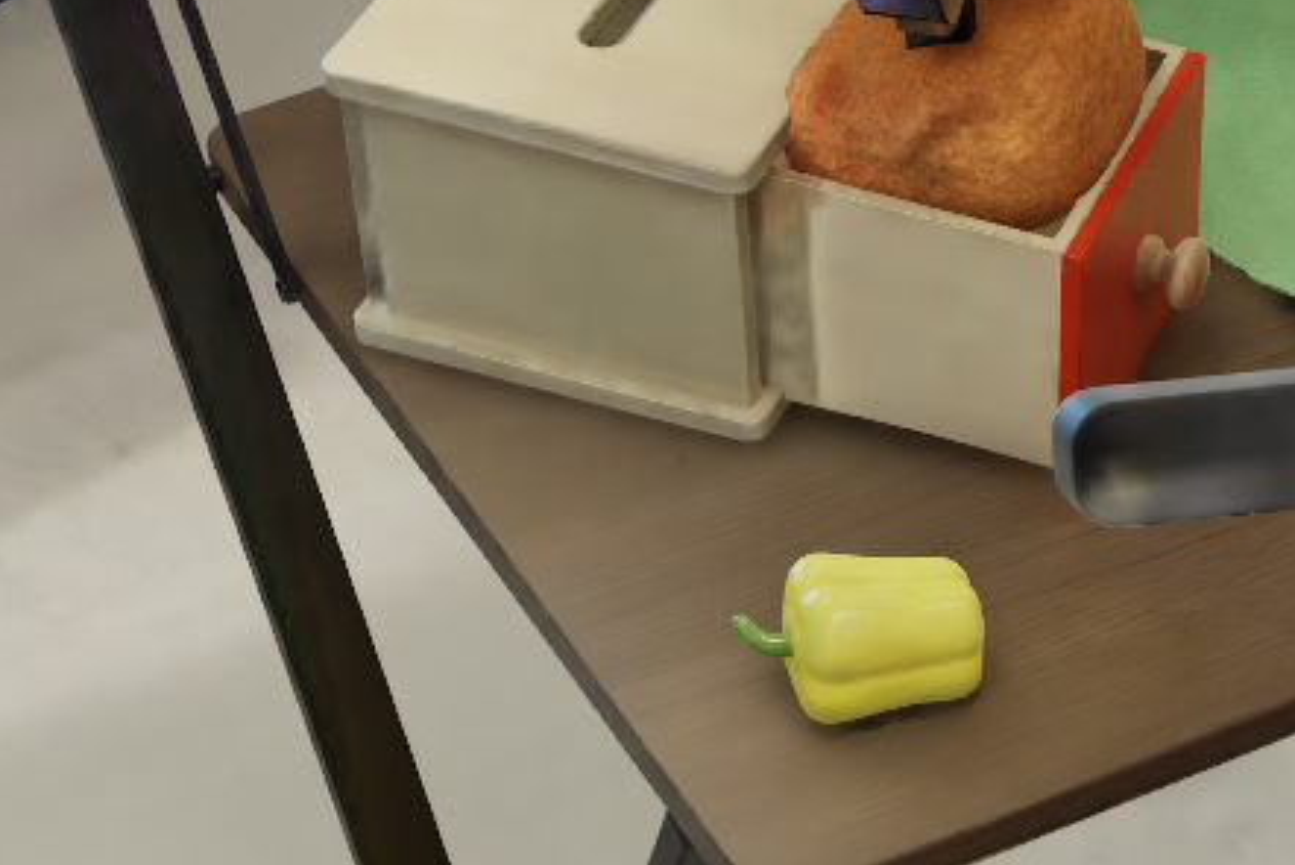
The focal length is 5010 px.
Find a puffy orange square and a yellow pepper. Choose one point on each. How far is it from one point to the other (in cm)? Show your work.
Puffy orange square: at (865, 98), depth ~ 154.2 cm
Yellow pepper: at (930, 637), depth ~ 150.0 cm
Difference across the image ~ 16.9 cm
Depth difference = 154.2 - 150.0 = 4.2 cm
Distance = sqrt(difference across the image**2 + depth difference**2) = sqrt(16.9**2 + 4.2**2) = 17.4 cm
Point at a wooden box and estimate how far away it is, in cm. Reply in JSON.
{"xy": [619, 233], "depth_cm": 158.2}
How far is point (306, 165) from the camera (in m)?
1.731
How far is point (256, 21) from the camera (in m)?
3.037
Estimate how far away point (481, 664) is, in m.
2.615
